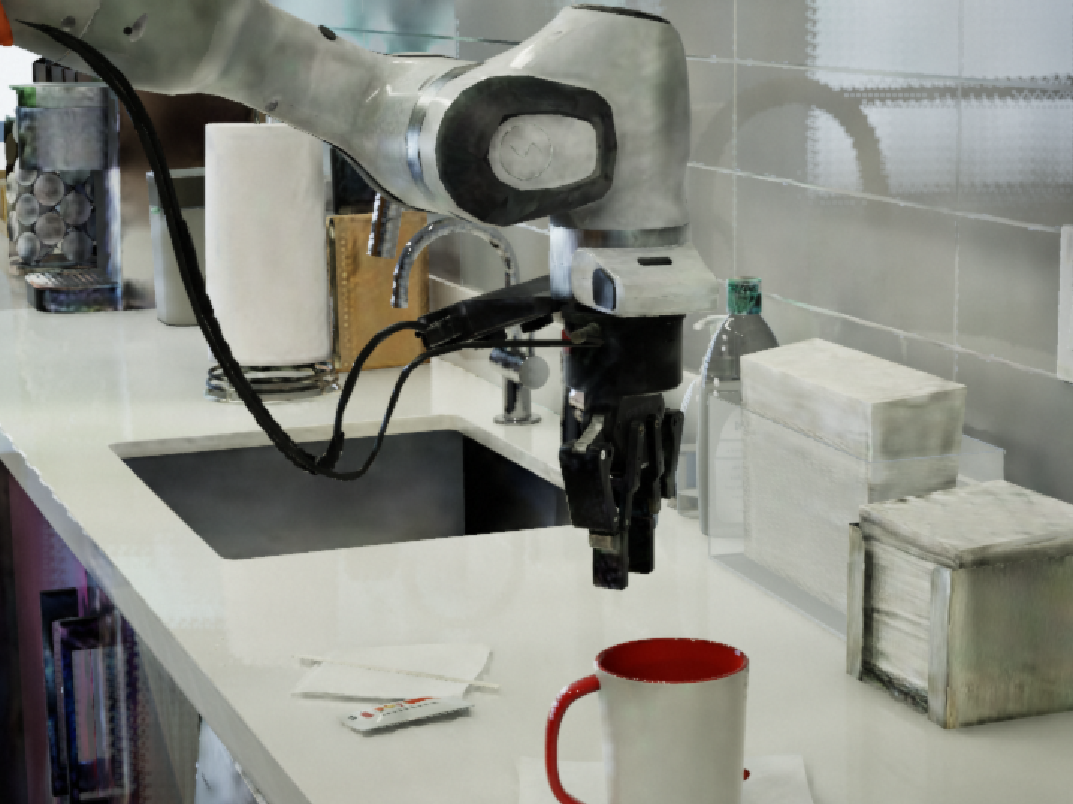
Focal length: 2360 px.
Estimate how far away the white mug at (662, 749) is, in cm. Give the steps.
True size ≈ 11.3 cm
Endpoints: (544, 749), (744, 749)
Size in the image = 744 - 544 = 200 px
Depth = focal length * true size / size in the image = 2360 * 11.3 / 200 = 133.3 cm
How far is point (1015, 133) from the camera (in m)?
1.76
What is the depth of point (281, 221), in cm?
274.5
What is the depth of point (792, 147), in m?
2.10
